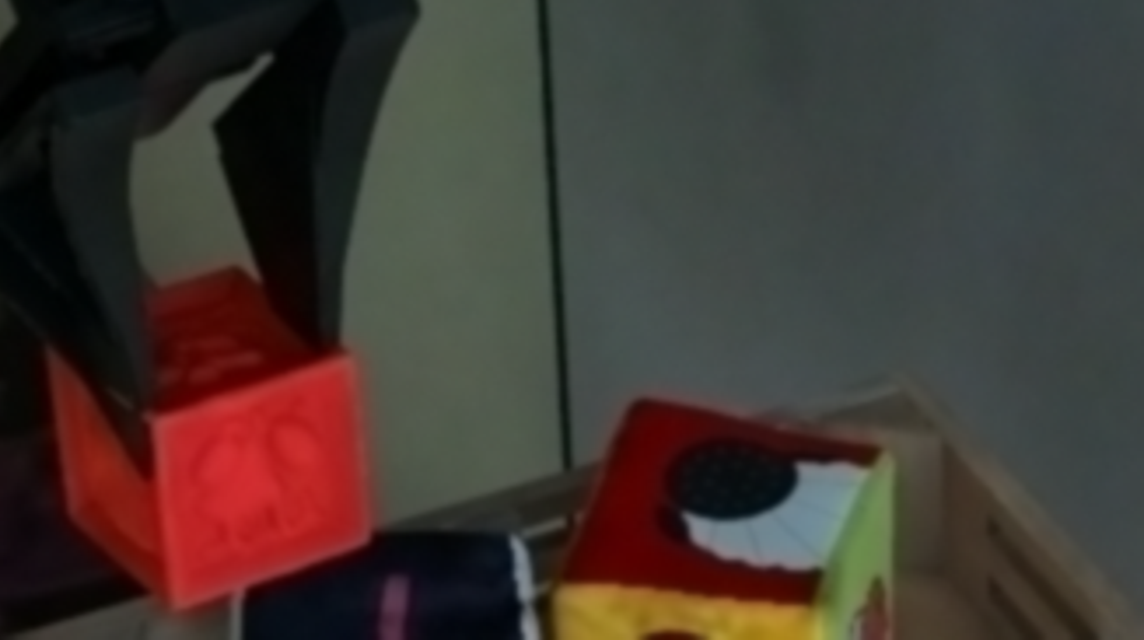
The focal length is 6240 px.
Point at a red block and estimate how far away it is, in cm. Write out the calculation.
Position in the image: (243, 435)
Endpoints: (159, 290), (261, 579)
Span in pixels = √((261 - 159)² + (579 - 290)²) = 306 px
Physical span ≈ 7.7 cm
Distance = focal length · physical span / span in pixels = 6240 · 7.7 / 306 = 157.0 cm
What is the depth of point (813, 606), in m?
1.671
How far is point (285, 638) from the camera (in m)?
1.672
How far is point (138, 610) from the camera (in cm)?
174.1
